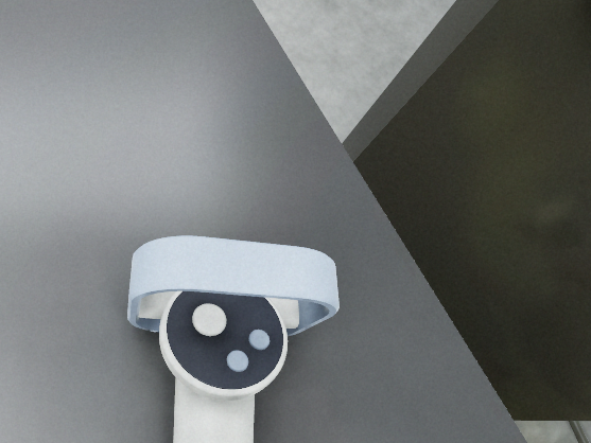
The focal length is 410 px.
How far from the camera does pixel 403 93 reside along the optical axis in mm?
993

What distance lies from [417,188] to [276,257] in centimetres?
80.8

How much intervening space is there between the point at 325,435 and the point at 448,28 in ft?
2.907

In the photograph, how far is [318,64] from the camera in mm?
1536

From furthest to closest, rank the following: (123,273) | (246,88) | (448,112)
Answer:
(448,112) > (246,88) > (123,273)

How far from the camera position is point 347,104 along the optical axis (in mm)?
1498

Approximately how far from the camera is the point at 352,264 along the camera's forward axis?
261mm

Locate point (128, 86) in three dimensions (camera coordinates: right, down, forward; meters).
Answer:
(-0.109, -0.086, 0.257)

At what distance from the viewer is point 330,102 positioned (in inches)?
58.05

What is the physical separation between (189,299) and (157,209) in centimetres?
7.8

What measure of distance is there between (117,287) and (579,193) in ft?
2.113

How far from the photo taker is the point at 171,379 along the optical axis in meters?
0.188

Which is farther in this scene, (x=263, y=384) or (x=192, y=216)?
(x=192, y=216)

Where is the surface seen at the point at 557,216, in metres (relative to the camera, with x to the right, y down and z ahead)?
(0.344, 0.003, 0.677)

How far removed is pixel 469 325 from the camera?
2.615 ft

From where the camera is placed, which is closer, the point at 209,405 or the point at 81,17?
the point at 209,405

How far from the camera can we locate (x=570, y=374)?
0.649 meters
